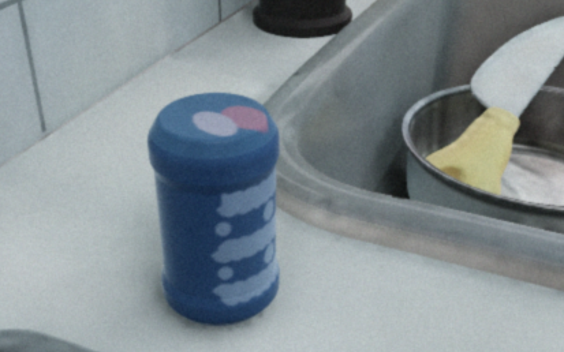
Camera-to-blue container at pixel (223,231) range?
11.7 centimeters

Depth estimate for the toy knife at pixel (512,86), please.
29.7 centimeters

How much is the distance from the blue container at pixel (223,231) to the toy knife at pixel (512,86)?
21.3 centimeters

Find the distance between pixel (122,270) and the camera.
14.2 centimeters

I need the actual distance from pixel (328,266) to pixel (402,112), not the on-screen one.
16.5 centimeters

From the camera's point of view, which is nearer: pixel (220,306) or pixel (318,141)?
pixel (220,306)

